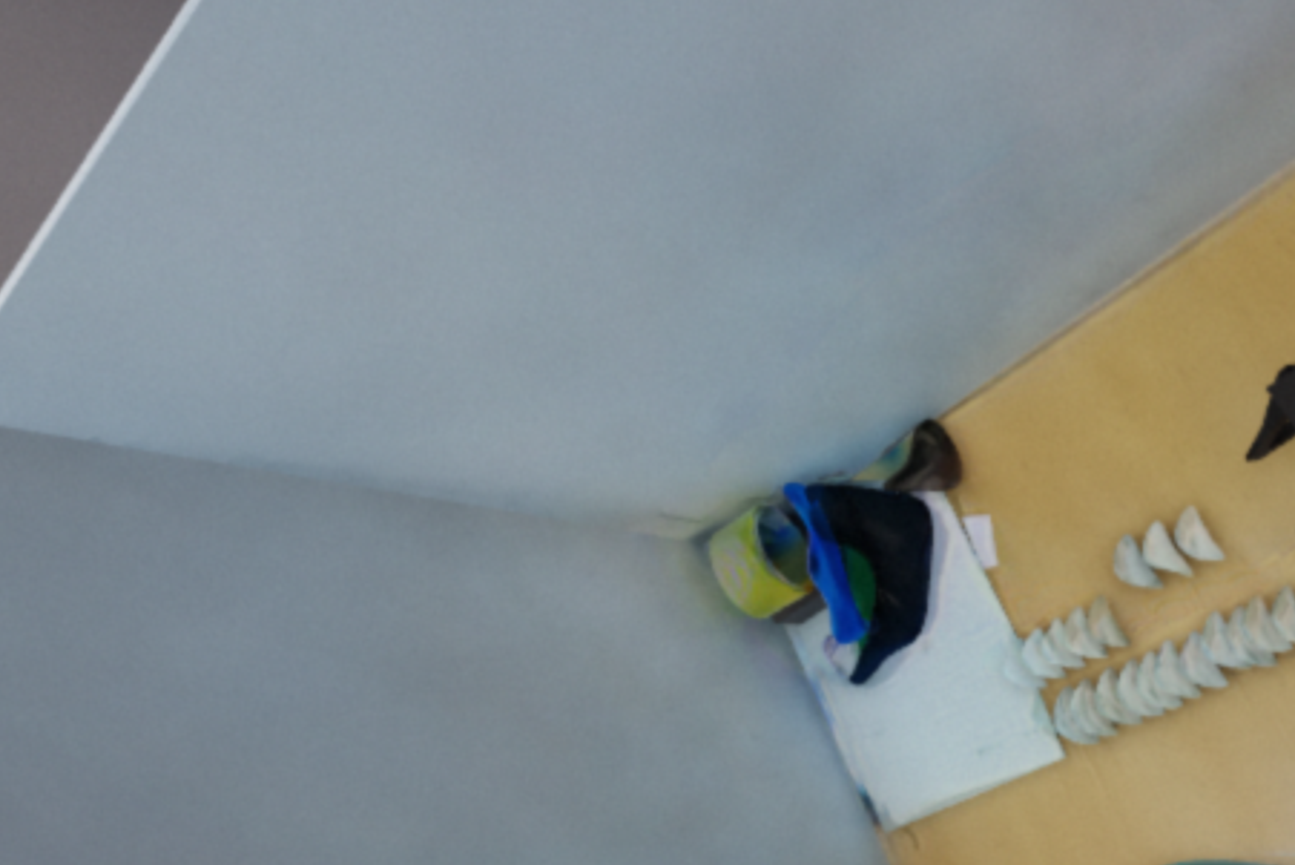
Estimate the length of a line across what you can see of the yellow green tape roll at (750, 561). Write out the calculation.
Physical size: about 8.2 cm
Edge pixels: (737, 519), (787, 605)
Apparent size = sqrt((787 - 737)^2 + (605 - 519)^2) = 99 px
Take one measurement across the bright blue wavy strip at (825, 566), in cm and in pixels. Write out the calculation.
Physical size: about 14.7 cm
Edge pixels: (784, 484), (860, 637)
Apparent size = sqrt((860 - 784)^2 + (637 - 484)^2) = 171 px
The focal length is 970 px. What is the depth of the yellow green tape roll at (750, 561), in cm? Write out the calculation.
Distance = focal length * physical size / apparent size = 970 * 8.2 / 99 = 80.3 cm
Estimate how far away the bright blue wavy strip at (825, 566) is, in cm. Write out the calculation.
Distance = focal length * physical size / apparent size = 970 * 14.7 / 171 = 83.4 cm
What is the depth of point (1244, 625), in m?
0.67
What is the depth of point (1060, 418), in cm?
78.2
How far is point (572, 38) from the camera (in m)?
0.40
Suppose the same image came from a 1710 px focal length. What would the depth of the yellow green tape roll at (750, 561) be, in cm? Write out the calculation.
Distance = focal length * physical size / apparent size = 1710 * 8.2 / 99 = 141.6 cm
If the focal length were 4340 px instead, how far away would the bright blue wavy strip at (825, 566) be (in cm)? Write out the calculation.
Distance = focal length * physical size / apparent size = 4340 * 14.7 / 171 = 373.1 cm
